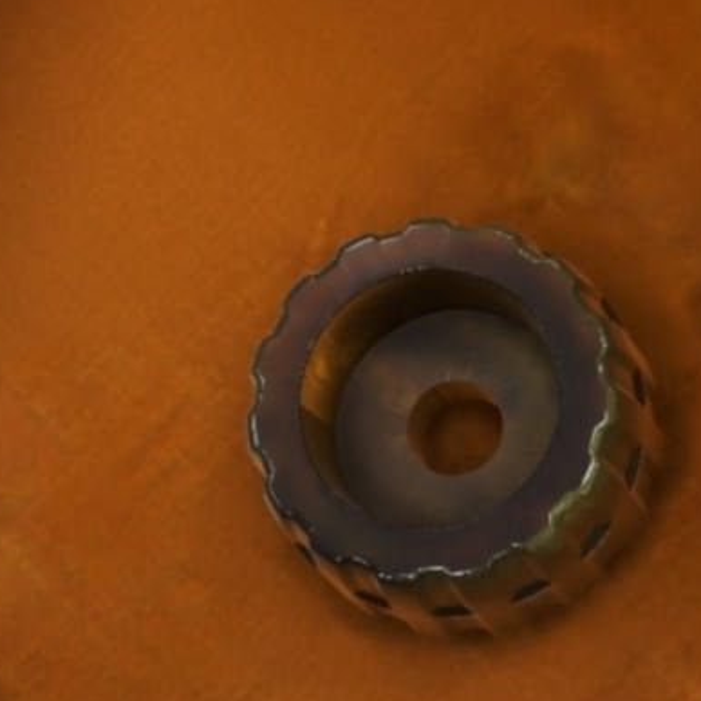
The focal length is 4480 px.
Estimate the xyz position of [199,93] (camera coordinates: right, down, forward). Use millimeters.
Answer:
(-25, -42, 733)

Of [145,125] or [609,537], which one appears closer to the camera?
[609,537]

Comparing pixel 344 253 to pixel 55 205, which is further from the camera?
pixel 55 205

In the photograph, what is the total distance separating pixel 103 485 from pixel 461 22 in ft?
0.311

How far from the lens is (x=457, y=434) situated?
70.8 cm

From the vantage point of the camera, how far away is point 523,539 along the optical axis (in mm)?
668

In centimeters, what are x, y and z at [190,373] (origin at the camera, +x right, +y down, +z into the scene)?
(-2.6, 0.4, 72.1)

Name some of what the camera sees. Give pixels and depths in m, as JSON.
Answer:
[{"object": "dark ridged cylinder", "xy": [356, 457], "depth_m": 0.697}]

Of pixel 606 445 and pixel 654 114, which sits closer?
pixel 606 445

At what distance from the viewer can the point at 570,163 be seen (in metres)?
0.717

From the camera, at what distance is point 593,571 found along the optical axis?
2.263 ft

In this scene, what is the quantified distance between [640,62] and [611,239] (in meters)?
0.030

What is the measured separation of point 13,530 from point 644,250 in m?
0.111

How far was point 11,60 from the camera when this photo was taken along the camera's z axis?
74.2 centimetres

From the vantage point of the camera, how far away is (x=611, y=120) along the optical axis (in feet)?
2.354

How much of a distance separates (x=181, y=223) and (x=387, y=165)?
0.035 m

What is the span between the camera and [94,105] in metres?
0.737

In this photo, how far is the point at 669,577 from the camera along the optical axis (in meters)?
0.695
